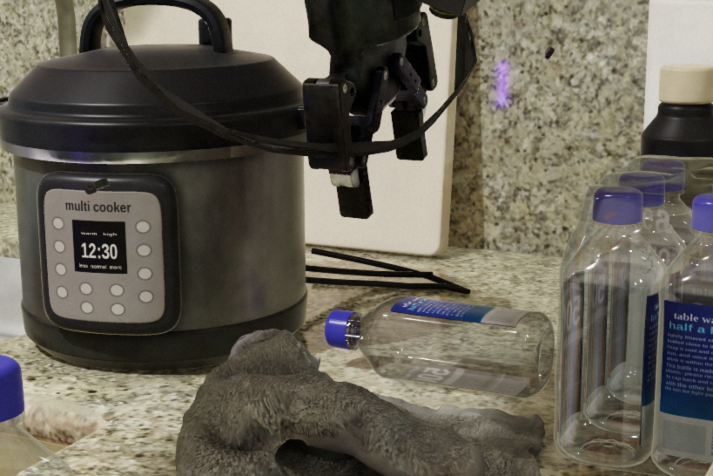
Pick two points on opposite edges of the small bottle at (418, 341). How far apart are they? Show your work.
Actual span ≈ 16.4 cm
Edges: (345, 333), (553, 357)
Span in the image = sqrt((553 - 345)^2 + (357 - 333)^2) = 209 px
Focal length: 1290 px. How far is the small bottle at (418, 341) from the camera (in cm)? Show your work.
Distance = focal length * actual span / span in the image = 1290 * 16.4 / 209 = 101.2 cm
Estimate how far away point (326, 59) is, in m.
1.456
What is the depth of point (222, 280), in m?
1.043
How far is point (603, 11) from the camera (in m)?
1.337
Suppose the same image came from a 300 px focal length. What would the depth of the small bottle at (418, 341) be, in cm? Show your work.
Distance = focal length * actual span / span in the image = 300 * 16.4 / 209 = 23.5 cm
